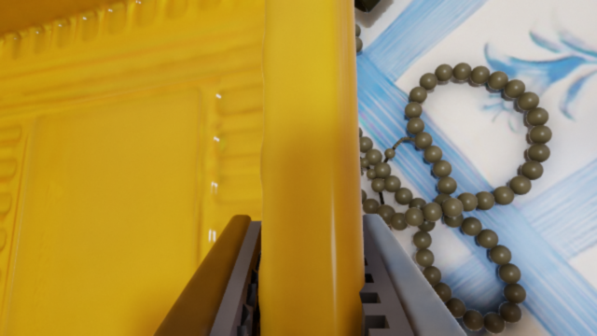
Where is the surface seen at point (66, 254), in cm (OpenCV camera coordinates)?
(-8.7, 3.2, 13.9)

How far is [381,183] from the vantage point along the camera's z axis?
180 mm

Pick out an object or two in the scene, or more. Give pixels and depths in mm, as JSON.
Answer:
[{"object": "dark green bead necklace", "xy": [412, 217], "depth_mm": 165}]

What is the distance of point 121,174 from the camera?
0.136m

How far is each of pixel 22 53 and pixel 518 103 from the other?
22.9 cm

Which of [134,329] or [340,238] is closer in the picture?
[340,238]

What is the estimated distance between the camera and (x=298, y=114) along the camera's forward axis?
1.79 inches

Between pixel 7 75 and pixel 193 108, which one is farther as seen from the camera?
pixel 7 75

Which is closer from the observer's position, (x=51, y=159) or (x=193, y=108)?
(x=193, y=108)

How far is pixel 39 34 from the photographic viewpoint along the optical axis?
16.9 centimetres

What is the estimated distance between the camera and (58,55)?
16.0 cm

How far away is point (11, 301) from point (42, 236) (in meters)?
0.028

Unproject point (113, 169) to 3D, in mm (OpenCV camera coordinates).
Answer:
(-69, 1, 138)

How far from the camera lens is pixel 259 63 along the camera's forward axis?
12.3 cm

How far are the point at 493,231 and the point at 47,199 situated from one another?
18.8cm

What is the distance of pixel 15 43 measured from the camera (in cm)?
17.4

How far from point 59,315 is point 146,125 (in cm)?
7.6

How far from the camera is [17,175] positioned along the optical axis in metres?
0.155
